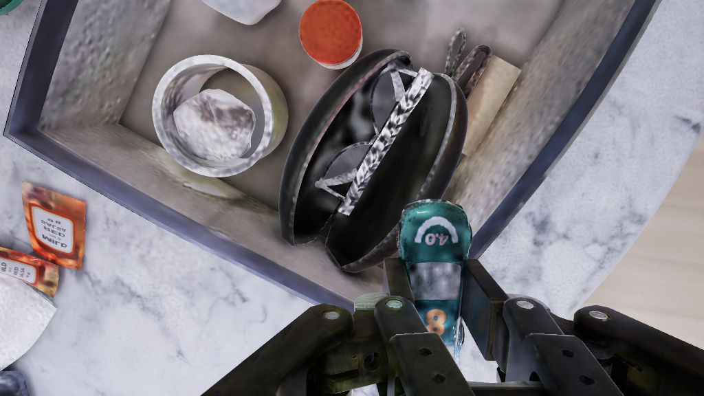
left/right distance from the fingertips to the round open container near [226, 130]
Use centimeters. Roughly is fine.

left: 12 centimeters

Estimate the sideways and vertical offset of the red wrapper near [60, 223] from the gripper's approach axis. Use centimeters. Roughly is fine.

left: 28 centimeters; down: 4 centimeters

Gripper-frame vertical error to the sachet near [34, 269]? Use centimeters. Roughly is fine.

down: 8 centimeters

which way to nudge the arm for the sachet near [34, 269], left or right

left

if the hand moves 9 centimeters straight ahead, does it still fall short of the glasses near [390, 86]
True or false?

true

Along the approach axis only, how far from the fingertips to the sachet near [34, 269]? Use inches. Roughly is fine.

8 inches

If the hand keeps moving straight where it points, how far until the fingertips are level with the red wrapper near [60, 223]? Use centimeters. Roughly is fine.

20 centimeters

